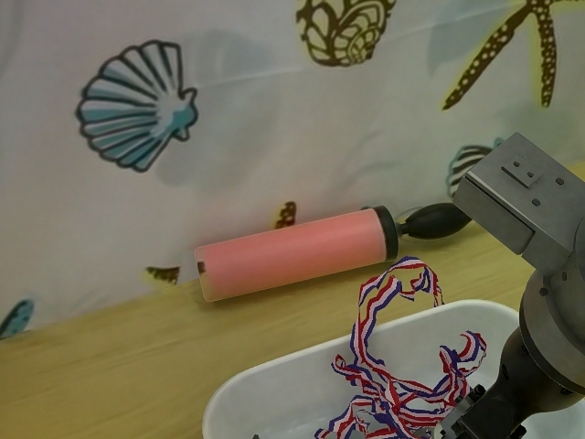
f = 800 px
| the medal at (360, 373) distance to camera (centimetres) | 57.4 |
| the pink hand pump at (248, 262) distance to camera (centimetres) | 68.0 |
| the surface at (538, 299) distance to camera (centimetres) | 36.6 |
